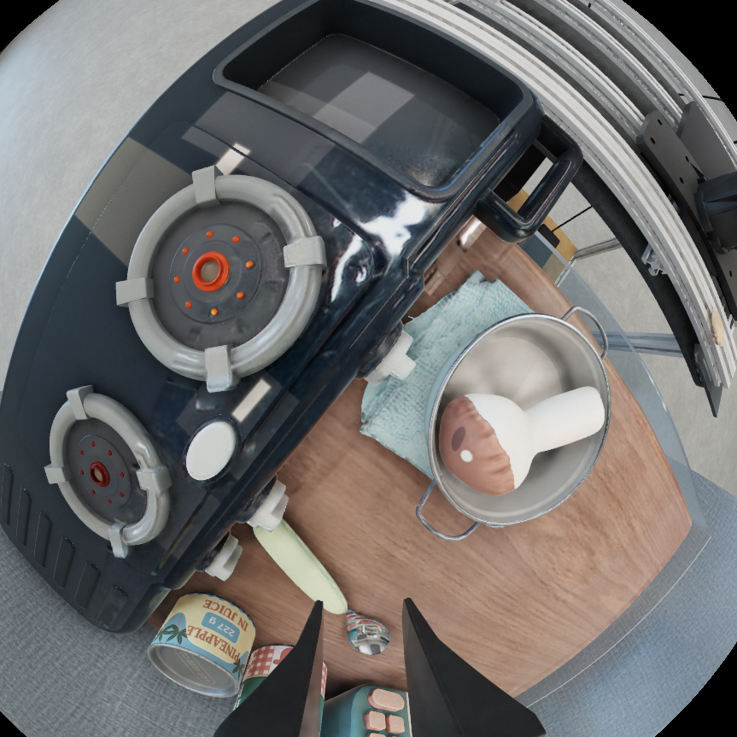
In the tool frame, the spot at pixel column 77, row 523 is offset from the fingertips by 17 cm left, 1 cm up and 3 cm forward.
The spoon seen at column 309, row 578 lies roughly 7 cm from the fingertips.
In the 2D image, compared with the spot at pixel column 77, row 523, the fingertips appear lower.
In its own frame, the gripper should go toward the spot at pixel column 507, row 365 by 8 cm right and 10 cm up.
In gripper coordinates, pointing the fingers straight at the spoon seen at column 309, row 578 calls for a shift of 3 cm left and 2 cm down.
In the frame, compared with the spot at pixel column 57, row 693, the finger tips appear higher.
